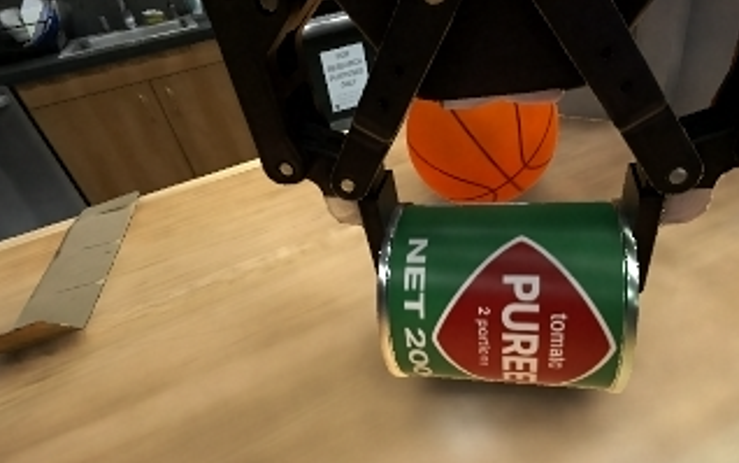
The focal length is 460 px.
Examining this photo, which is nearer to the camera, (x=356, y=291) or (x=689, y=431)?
(x=689, y=431)

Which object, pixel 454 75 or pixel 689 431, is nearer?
pixel 454 75

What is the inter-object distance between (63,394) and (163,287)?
0.074 m

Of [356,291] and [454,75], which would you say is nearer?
[454,75]

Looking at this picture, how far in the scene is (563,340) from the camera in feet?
0.414

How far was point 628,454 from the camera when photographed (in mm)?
139

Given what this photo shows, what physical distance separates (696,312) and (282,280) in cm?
20.3

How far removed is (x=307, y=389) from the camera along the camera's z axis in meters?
0.193

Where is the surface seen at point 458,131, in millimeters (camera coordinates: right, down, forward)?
(47, -49, 229)

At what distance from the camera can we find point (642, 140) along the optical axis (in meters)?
0.107

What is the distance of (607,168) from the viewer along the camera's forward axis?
287 millimetres

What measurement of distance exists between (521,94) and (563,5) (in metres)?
0.023

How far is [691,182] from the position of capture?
109mm

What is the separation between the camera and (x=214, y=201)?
35.9 centimetres

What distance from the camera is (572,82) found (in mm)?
107

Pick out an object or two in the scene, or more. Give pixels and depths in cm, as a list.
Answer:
- cardboard strip (75, 285): 29.8 cm

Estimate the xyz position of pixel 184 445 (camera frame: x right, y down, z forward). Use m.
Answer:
(-0.071, 0.086, 0.184)
